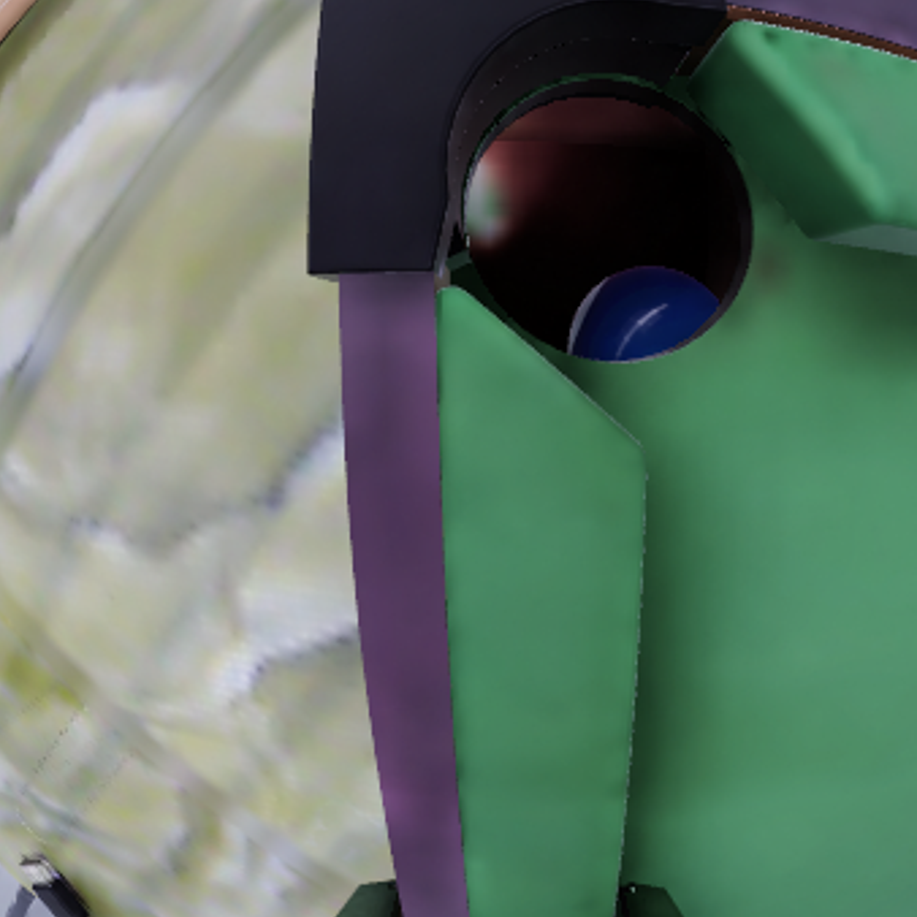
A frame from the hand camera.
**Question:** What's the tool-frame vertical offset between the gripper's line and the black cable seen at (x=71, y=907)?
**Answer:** down: 12.0 centimetres

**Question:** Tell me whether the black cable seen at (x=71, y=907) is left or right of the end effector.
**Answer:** left

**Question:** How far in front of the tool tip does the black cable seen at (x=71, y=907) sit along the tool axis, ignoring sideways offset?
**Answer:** about 5.9 centimetres

